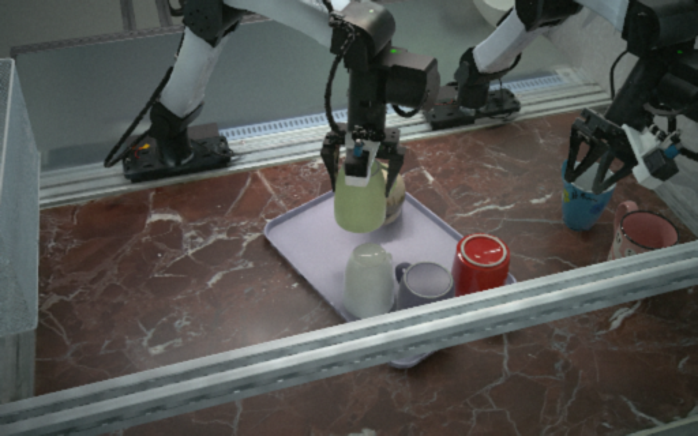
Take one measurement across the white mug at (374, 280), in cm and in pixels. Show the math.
Actual size ≈ 7.6 cm
Edge pixels: (343, 280), (393, 280)
Size in the image = 393 - 343 = 50 px
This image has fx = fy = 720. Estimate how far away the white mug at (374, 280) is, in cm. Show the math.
Distance from the camera = focal length * actual size / size in the image = 720 * 7.6 / 50 = 109.4 cm
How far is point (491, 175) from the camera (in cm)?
137.1
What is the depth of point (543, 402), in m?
1.01
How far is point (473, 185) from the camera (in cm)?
134.7
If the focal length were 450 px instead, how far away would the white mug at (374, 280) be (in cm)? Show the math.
Distance from the camera = focal length * actual size / size in the image = 450 * 7.6 / 50 = 68.4 cm
